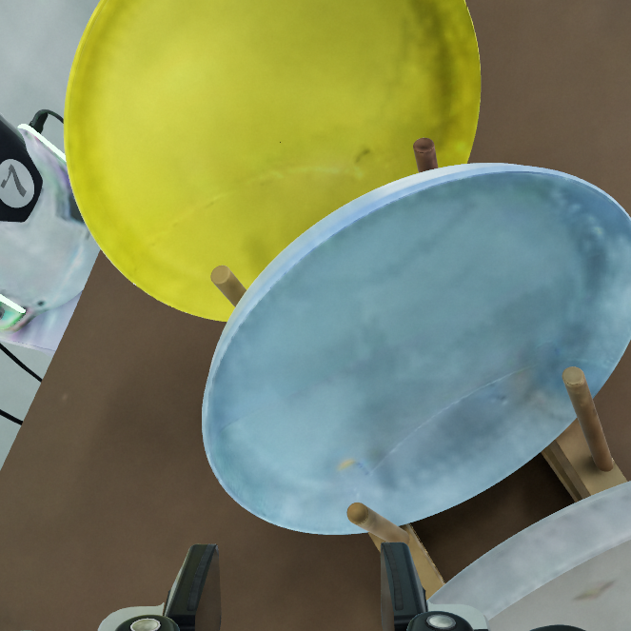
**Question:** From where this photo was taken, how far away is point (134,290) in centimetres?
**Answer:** 50.8 centimetres.

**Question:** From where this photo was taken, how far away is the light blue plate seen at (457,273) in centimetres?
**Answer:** 26.8 centimetres.

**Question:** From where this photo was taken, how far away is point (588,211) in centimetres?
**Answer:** 26.6 centimetres.

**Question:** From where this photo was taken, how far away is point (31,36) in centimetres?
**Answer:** 110.2 centimetres.

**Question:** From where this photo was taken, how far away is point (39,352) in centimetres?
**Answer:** 123.8 centimetres.

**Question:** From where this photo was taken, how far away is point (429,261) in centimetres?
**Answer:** 26.0 centimetres.

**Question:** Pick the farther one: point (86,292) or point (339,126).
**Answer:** Point (86,292).

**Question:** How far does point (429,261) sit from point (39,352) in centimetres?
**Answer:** 111.1 centimetres.

